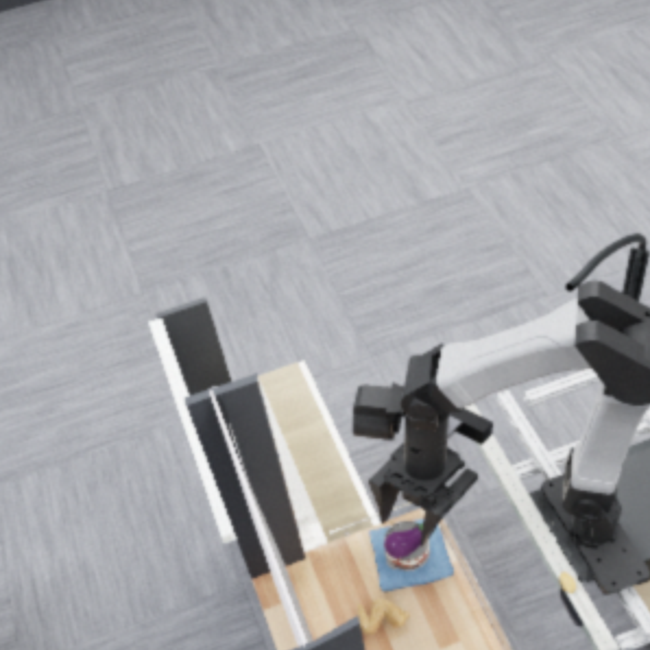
Is the spot at pixel (x=461, y=247) nearer to the point the photo was taken from than the blue cloth at (x=437, y=561)? Reply YES or NO.
NO
How far does the spot at pixel (x=118, y=245) sit from the blue cloth at (x=437, y=561), in feet?
5.9 ft
What is the distance between the camera and the spot at pixel (x=581, y=563), in feet?
4.2 ft
the depth at the spot at pixel (x=491, y=155), in feet?
9.6 ft
Let me know the depth of the spot at pixel (x=118, y=245). I need it in feet.
9.3 ft
